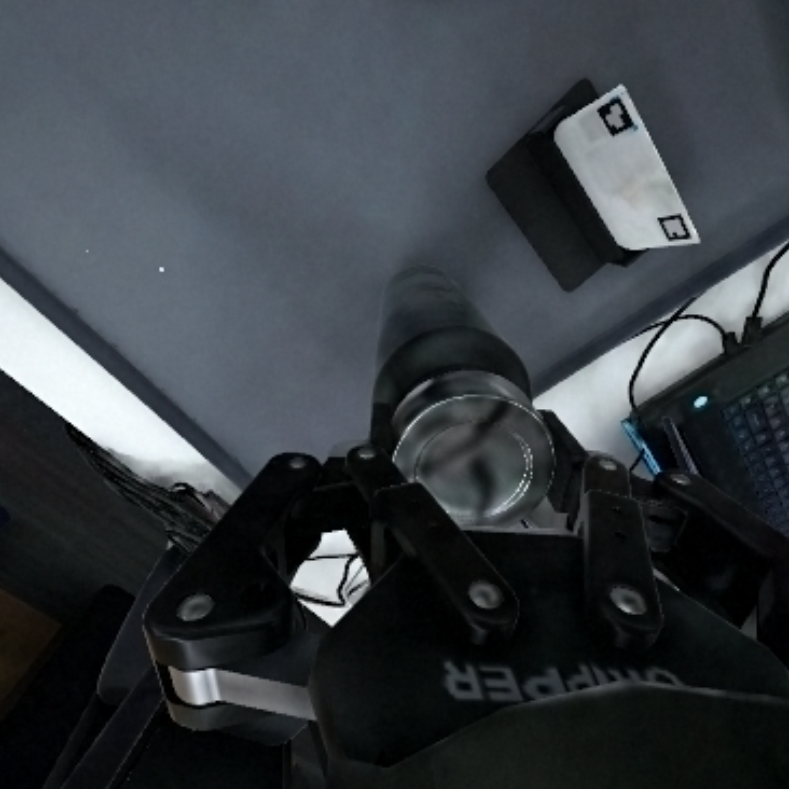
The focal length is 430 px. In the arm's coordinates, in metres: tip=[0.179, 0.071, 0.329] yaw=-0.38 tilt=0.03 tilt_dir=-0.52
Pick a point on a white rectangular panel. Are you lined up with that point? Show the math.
White rectangular panel: at (630, 192)
Going straight down, the gripper lands at: (410, 301)
Error right in the image ~ 0.151 m
Error up in the image ~ 0.094 m
Image right, in the arm's axes = (cos(yaw), sin(yaw)) = (cos(-0.38), sin(-0.38)) = (0.929, -0.371)
Image up, in the arm's axes = (-sin(yaw), cos(yaw)) = (0.371, 0.929)
Move = error right * image right + error up * image up = 0.151 * (0.929, -0.371) + 0.094 * (0.371, 0.929) = (0.175, 0.031) m
New position = tip + move = (0.179, 0.071) + (0.175, 0.031) = (0.354, 0.102) m
Distance to move = sqrt(0.175**2 + 0.031**2) = 0.178 m
Lined up (within 0.02 m)? 0.178 >= 0.02, so no
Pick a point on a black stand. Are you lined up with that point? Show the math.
Black stand: at (548, 180)
Going straight down, the gripper lands at: (410, 301)
Error right in the image ~ 0.108 m
Error up in the image ~ 0.100 m
Image right, in the arm's axes = (cos(yaw), sin(yaw)) = (cos(-0.38), sin(-0.38)) = (0.929, -0.371)
Image up, in the arm's axes = (-sin(yaw), cos(yaw)) = (0.371, 0.929)
Move = error right * image right + error up * image up = 0.108 * (0.929, -0.371) + 0.100 * (0.371, 0.929) = (0.137, 0.053) m
New position = tip + move = (0.179, 0.071) + (0.137, 0.053) = (0.316, 0.124) m
Distance to move = sqrt(0.137**2 + 0.053**2) = 0.147 m
Lined up (within 0.02 m)? 0.147 >= 0.02, so no
